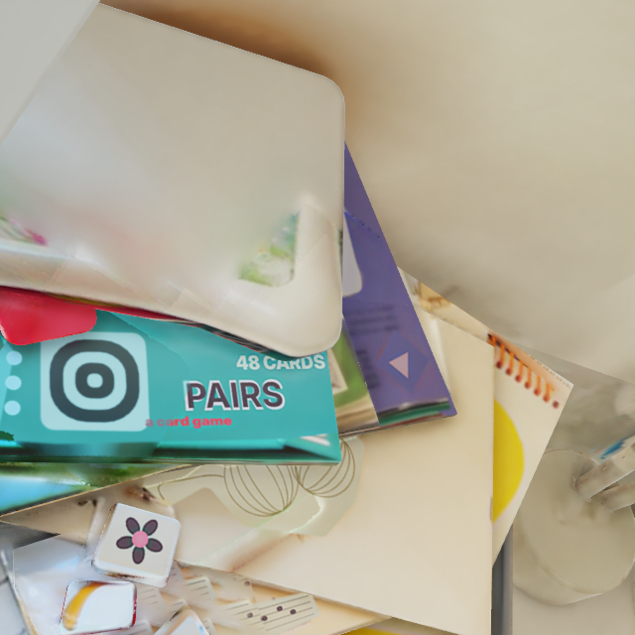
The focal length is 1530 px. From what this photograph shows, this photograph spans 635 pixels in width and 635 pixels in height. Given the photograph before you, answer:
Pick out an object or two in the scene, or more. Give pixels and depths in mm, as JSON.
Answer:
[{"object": "red card", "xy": [22, 326], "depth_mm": 667}, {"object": "picture card", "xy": [139, 546], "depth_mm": 672}]

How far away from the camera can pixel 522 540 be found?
1016 mm

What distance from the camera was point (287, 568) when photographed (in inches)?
27.51

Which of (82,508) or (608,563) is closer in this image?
(82,508)

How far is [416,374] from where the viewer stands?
30.79 inches

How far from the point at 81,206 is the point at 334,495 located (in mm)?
181

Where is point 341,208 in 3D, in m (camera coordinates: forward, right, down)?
(0.747, 0.012, -0.053)

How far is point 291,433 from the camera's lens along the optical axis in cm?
70.0

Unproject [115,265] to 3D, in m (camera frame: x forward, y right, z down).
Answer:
(0.688, -0.091, -0.023)

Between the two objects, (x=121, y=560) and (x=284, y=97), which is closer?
(x=121, y=560)

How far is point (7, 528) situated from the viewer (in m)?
0.660

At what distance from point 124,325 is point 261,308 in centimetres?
6.4

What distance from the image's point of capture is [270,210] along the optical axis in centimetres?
72.9

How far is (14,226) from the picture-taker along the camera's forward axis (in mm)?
674

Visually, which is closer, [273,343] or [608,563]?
[273,343]

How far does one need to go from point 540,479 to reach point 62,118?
47.6 cm

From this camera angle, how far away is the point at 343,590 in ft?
2.316

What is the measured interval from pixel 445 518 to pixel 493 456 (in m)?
0.061
